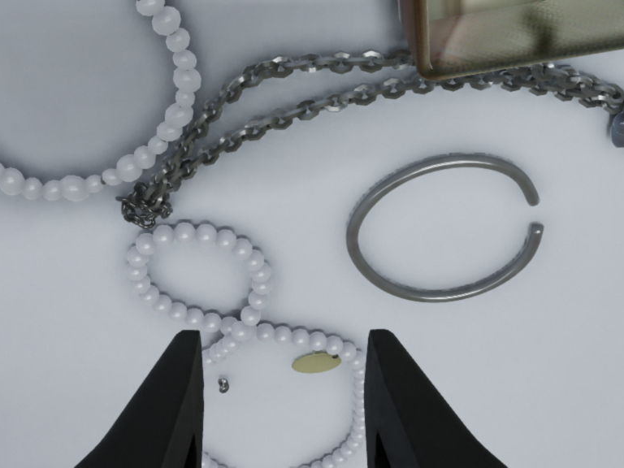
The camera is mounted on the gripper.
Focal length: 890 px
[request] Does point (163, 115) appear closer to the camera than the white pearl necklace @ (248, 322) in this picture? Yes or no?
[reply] yes
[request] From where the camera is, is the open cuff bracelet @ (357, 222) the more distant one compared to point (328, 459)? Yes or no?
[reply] no
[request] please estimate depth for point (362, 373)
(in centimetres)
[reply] That's 33.1 centimetres.
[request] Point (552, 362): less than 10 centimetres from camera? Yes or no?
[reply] no
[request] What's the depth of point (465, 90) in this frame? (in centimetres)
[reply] I'd say 24.8 centimetres.
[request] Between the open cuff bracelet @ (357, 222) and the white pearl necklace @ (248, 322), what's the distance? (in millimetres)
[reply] It's about 53 millimetres.
